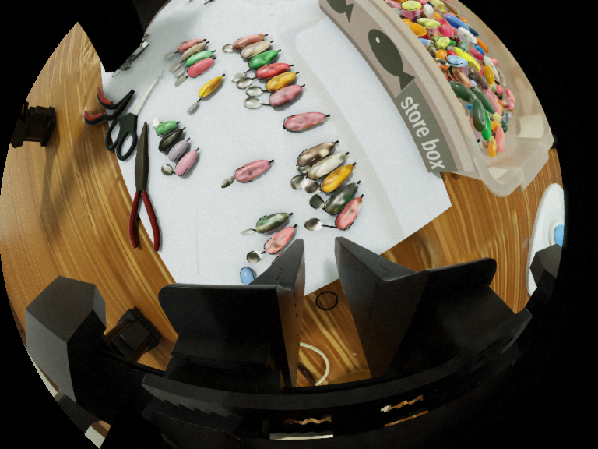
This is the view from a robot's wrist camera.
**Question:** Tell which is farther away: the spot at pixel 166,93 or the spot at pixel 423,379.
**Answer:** Checking the spot at pixel 166,93 against the spot at pixel 423,379, the farther from the camera turns out to be the spot at pixel 166,93.

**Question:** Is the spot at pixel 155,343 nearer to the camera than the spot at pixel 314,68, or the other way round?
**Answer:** Looking at the spot at pixel 314,68 and the spot at pixel 155,343, the camera sits closer to the spot at pixel 314,68.

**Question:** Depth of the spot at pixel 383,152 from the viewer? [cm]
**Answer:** The camera sees the spot at pixel 383,152 at a depth of 18.3 cm.

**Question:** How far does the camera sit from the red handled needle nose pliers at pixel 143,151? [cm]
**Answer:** Relative to the camera, the red handled needle nose pliers at pixel 143,151 sits at a depth of 17.2 cm.

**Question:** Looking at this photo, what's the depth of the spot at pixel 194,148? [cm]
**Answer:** The camera is separated from the spot at pixel 194,148 by 18.1 cm.

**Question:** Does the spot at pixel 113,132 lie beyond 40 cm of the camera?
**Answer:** nope

